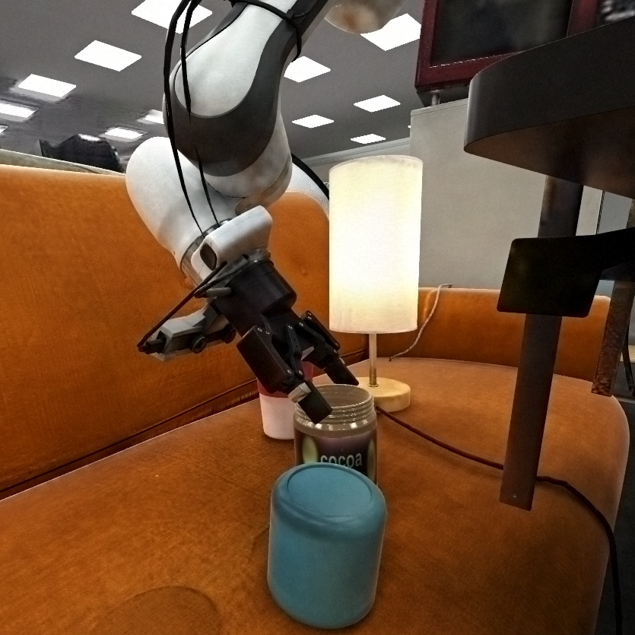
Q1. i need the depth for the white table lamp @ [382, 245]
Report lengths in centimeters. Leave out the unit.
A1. 59.4

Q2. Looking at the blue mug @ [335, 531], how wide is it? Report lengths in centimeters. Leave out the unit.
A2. 7.7

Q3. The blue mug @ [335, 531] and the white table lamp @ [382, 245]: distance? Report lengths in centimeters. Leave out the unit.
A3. 44.3

